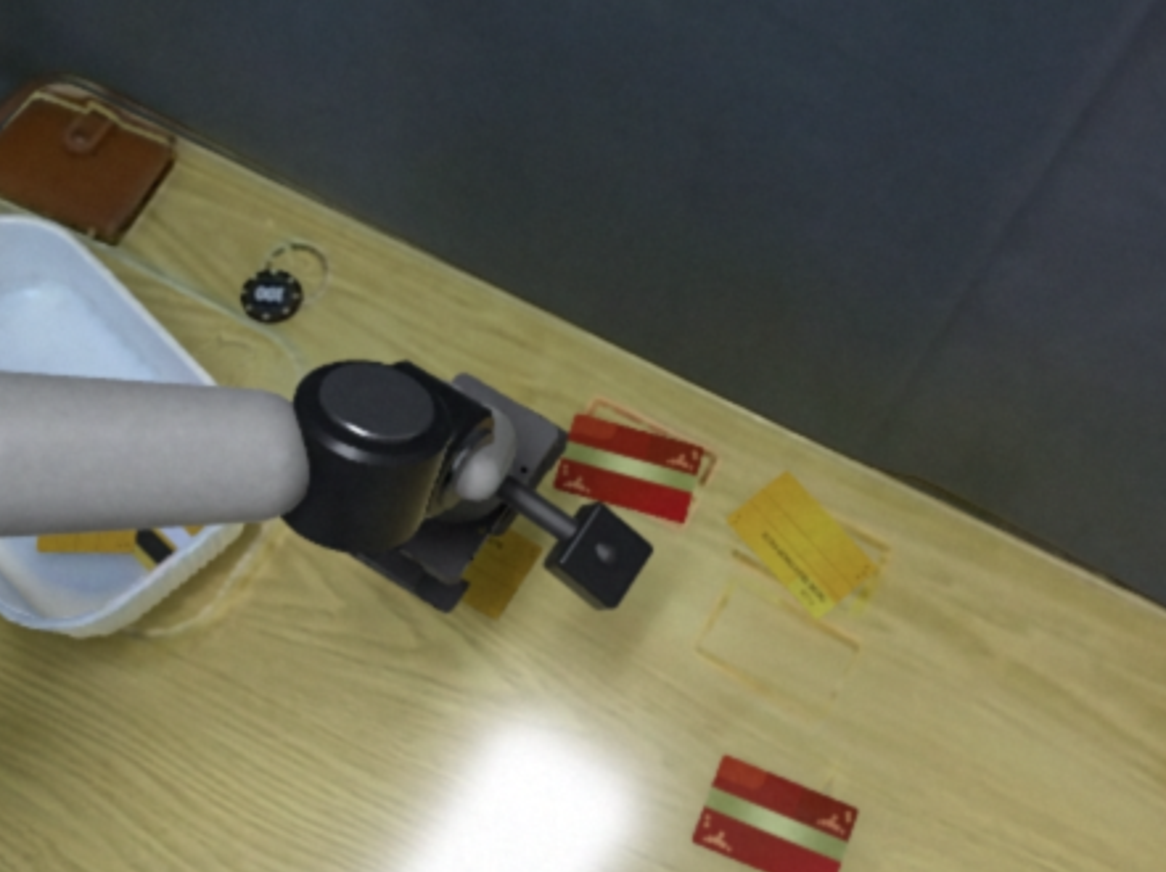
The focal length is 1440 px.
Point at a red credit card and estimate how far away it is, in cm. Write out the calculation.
Position in the image: (781, 825)
Opposite edges: (707, 798), (843, 853)
Span in pixels = √((843 − 707)² + (853 − 798)²) = 147 px
Physical span ≈ 8.5 cm
Depth = focal length × physical span ÷ span in pixels = 1440 × 8.5 ÷ 147 = 83.3 cm
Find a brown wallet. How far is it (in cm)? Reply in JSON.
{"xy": [88, 165], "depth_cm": 93.8}
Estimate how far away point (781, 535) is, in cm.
91.2
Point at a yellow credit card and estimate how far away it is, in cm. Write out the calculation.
Position in the image: (770, 519)
Opposite edges: (756, 494), (846, 594)
Span in pixels = √((846 − 756)² + (594 − 494)²) = 135 px
Physical span ≈ 8.6 cm
Depth = focal length × physical span ÷ span in pixels = 1440 × 8.6 ÷ 135 = 91.7 cm
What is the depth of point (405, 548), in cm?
73.4
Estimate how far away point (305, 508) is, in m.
0.577
